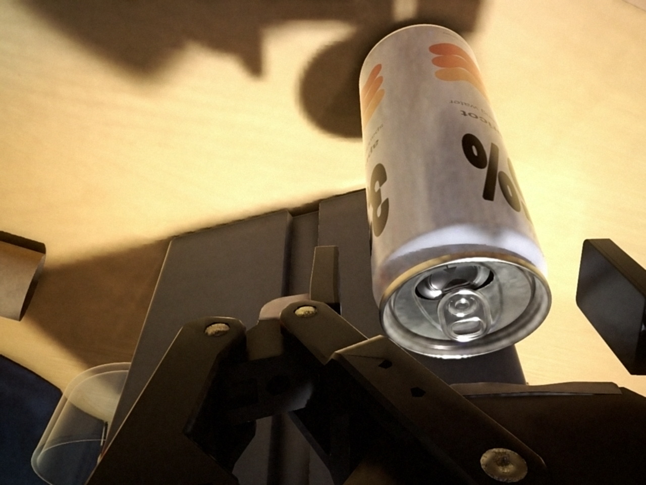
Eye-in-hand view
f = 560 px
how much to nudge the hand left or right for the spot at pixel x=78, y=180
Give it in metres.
left: 0.19 metres
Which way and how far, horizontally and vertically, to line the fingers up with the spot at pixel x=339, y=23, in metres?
left: 0.04 metres, up: 0.07 metres
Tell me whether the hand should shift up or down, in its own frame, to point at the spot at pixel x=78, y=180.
down
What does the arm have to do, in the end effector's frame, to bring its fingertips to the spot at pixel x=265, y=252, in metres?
left: 0.08 metres, down: 0.06 metres, forward: 0.14 metres
